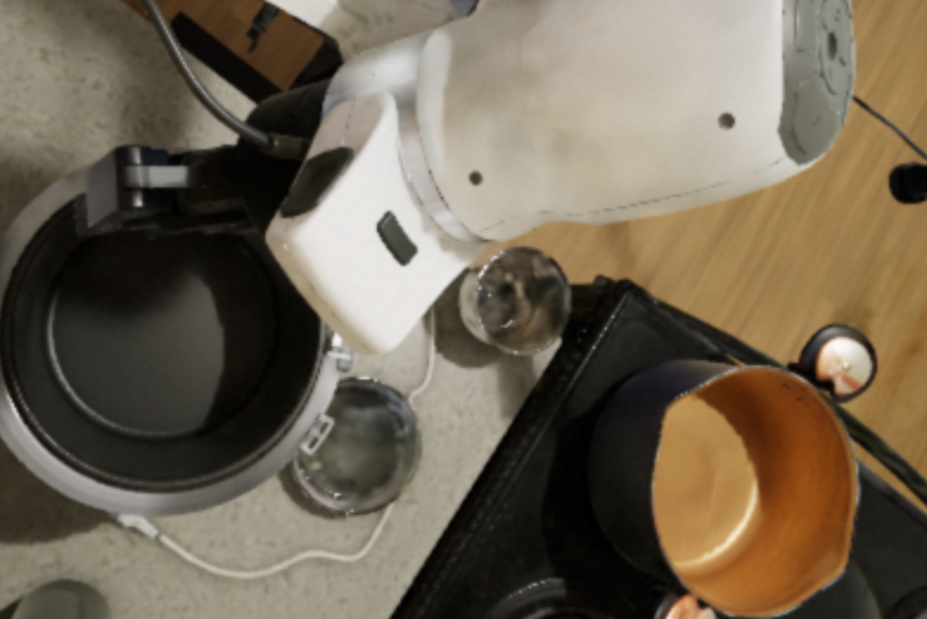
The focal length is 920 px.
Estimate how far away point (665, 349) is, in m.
1.010
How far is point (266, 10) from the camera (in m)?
0.981
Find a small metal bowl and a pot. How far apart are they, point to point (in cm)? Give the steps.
Small metal bowl: at (525, 309), depth: about 99.5 cm
Pot: at (743, 477), depth: about 100.0 cm
Difference across the image: about 29.9 cm
Depth difference = 100.0 - 99.5 = 0.5 cm
Total distance = sqrt(difference across the image^2 + depth difference^2) = sqrt(29.9^2 + 0.5^2) = 29.9 cm
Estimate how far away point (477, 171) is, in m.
0.325
